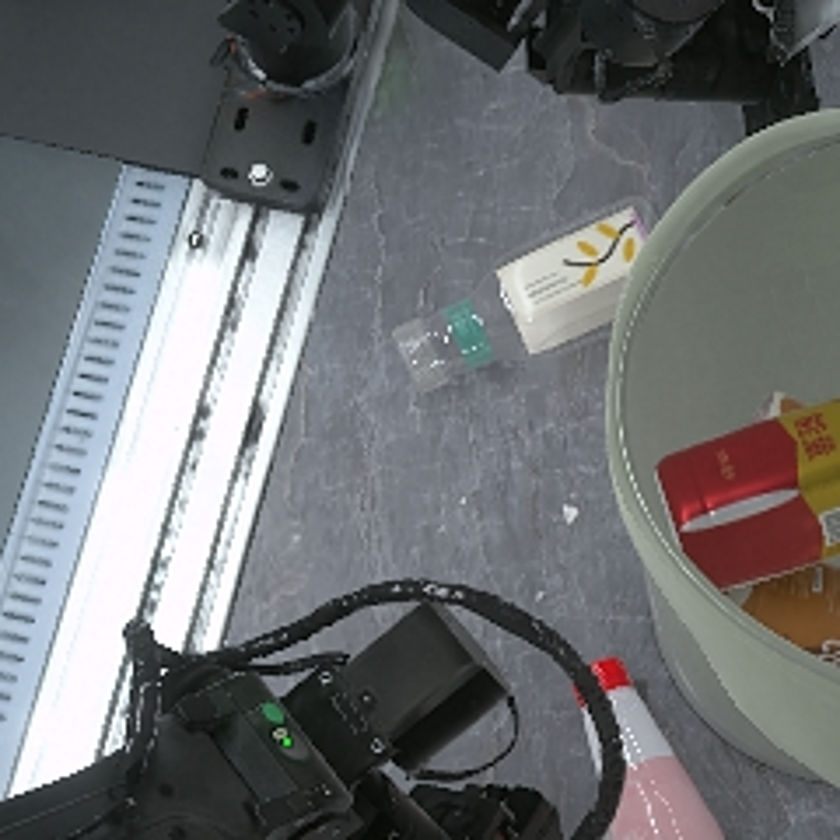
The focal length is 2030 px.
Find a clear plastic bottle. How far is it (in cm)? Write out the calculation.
Location: (526, 320)
Edges: (525, 245), (577, 349)
Size in the image = √((577 - 525)² + (349 - 245)²) = 116 px
True size ≈ 6.7 cm
Depth = focal length × true size / size in the image = 2030 × 6.7 / 116 = 117.2 cm
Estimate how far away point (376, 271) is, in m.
1.162
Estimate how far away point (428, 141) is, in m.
1.183
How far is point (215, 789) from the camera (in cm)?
77.9
